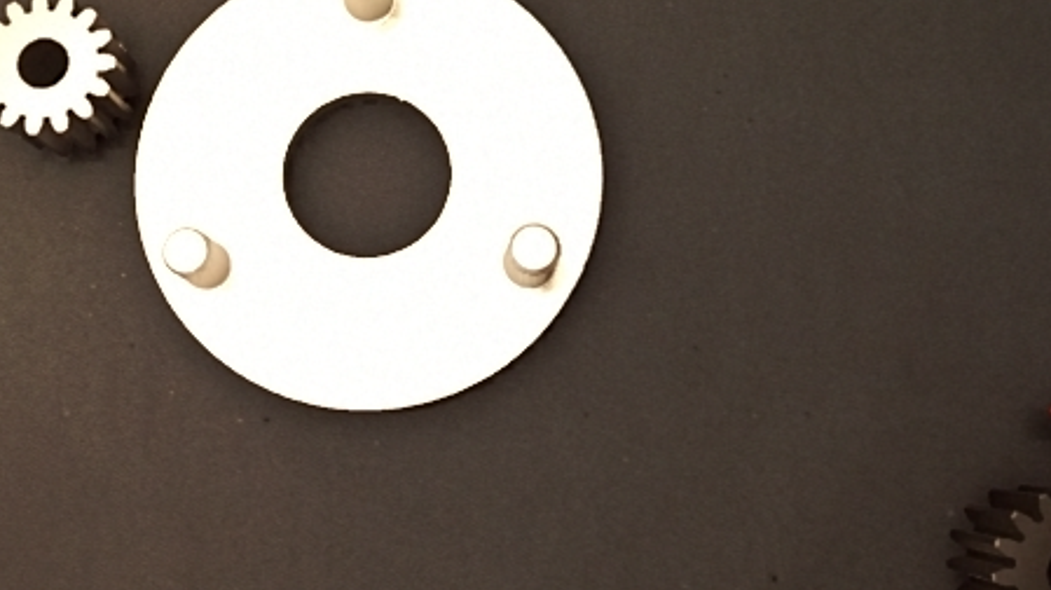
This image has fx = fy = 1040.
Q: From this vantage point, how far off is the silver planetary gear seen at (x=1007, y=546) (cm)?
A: 26.5
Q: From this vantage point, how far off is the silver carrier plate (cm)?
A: 28.0
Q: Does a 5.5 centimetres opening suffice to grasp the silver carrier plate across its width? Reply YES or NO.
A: NO
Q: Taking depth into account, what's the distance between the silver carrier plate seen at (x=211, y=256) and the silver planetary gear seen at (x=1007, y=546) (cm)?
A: 21.9
